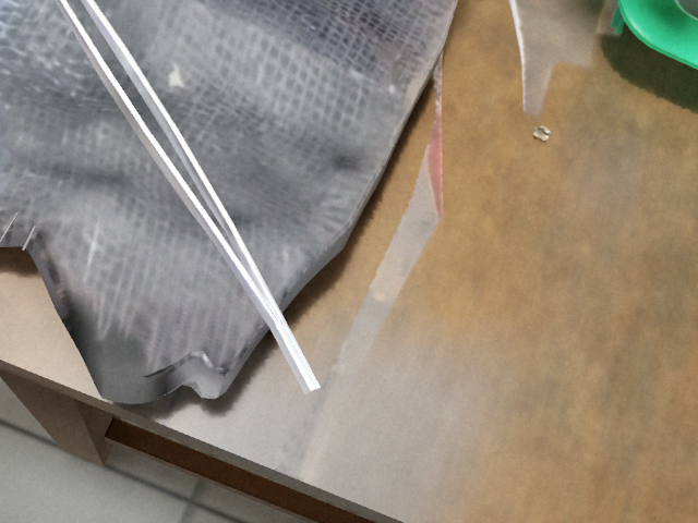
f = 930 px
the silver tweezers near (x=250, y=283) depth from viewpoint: 238 millimeters
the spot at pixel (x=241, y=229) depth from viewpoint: 248 millimeters
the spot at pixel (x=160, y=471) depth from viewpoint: 1074 millimeters
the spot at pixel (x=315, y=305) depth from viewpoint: 293 millimeters
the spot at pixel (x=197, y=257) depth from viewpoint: 245 millimeters
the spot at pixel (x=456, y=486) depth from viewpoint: 287 millimeters
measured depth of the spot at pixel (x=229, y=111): 261 millimeters
